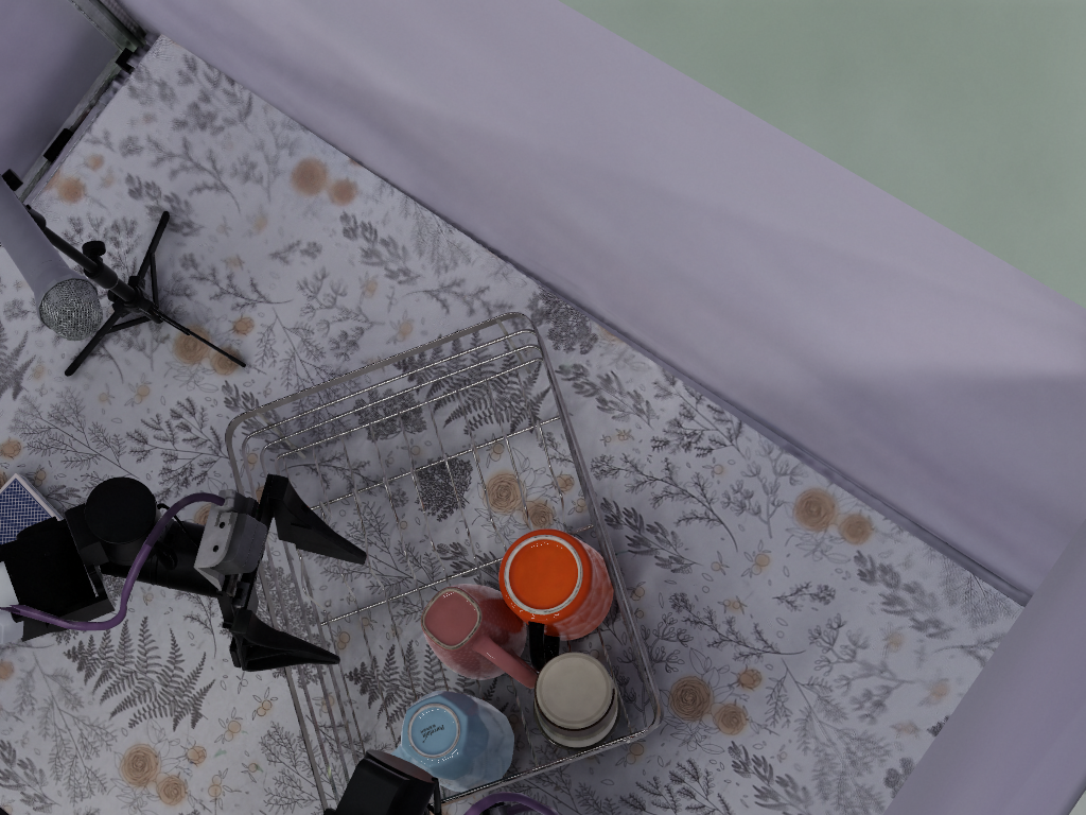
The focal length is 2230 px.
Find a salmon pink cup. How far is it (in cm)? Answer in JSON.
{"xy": [477, 641], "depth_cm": 191.5}
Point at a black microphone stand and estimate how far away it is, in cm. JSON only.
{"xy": [95, 267], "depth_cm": 206.3}
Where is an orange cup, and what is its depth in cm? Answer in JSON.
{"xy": [550, 576], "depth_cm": 192.6}
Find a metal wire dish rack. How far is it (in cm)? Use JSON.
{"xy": [550, 765], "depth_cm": 188.1}
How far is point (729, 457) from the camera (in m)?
2.03
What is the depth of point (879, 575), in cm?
197.1
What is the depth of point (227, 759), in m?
2.08
